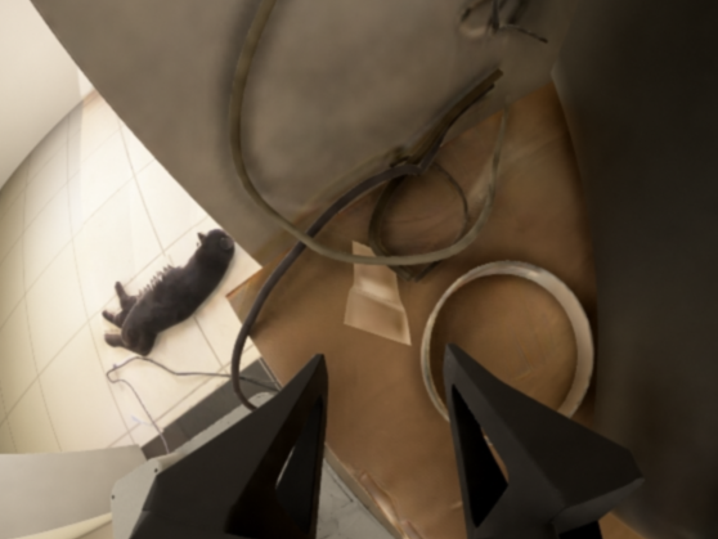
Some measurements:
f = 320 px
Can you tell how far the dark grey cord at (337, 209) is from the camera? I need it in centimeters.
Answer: 14.5cm
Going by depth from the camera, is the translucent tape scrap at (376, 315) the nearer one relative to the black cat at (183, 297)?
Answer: yep
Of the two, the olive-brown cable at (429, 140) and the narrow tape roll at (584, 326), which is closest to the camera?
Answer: the narrow tape roll
